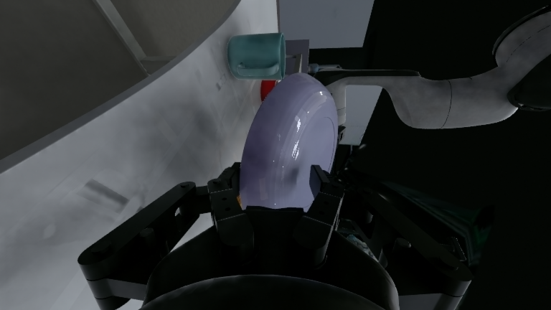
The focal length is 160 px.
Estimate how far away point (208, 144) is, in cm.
26.3
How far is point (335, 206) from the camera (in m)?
0.081
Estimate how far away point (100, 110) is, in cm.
12.7
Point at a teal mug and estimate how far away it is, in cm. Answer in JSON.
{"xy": [264, 65], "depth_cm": 28.9}
